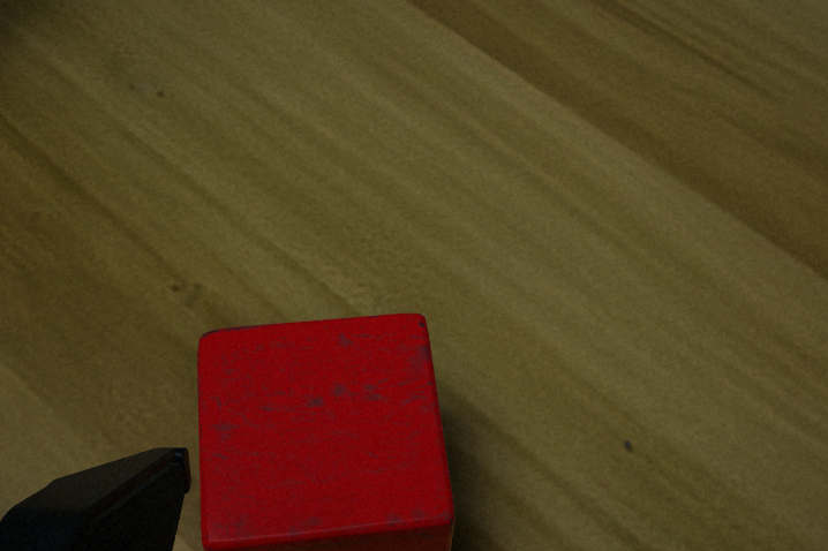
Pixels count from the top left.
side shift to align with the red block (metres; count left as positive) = +0.021
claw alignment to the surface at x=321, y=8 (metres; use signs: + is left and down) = [+0.045, -0.017]
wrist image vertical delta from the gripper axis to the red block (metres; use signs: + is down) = +0.029
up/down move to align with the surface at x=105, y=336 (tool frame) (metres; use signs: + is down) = +0.034
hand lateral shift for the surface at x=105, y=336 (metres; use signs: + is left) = +0.083
